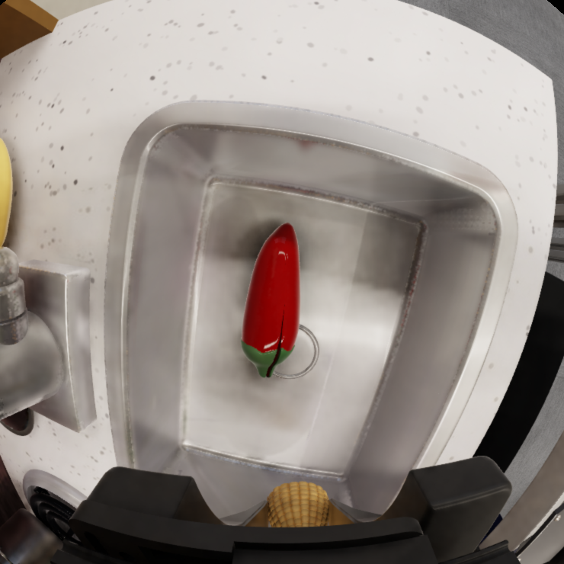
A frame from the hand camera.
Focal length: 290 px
In its own frame, the gripper should go toward the red chili pepper by 2 cm left and 10 cm up.
The forward offset of the red chili pepper from the gripper's fingertips along the gripper's axis is 4 cm.
